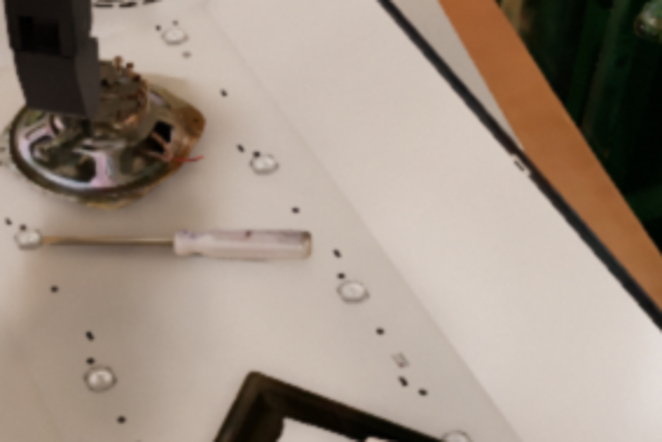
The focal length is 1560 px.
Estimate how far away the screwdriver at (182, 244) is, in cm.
94.3
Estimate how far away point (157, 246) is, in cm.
93.9
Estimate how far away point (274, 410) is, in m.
0.847
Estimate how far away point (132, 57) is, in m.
1.068
